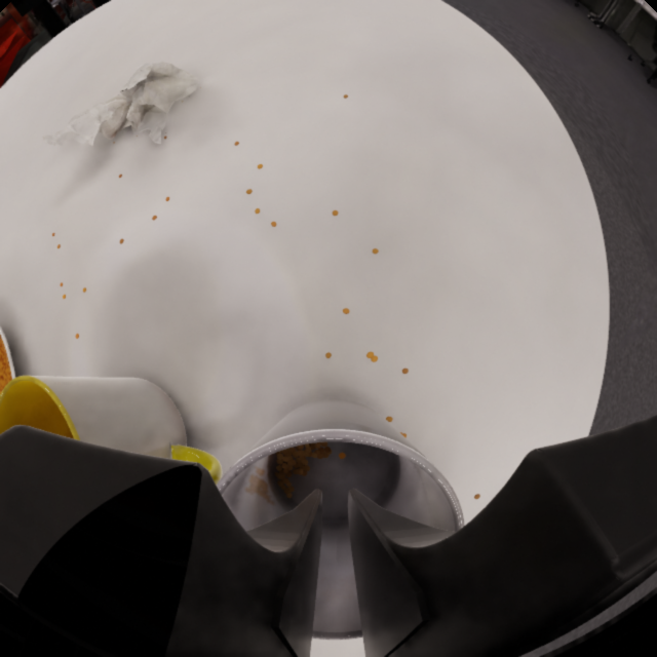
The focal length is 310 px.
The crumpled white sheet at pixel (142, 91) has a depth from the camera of 0.19 metres.
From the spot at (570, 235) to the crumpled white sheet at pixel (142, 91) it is 0.39 metres.
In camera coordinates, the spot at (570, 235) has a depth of 0.20 metres.
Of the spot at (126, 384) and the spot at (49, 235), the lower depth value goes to the spot at (126, 384).
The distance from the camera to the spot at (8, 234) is 0.21 metres.
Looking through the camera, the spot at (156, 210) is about 0.20 metres away.
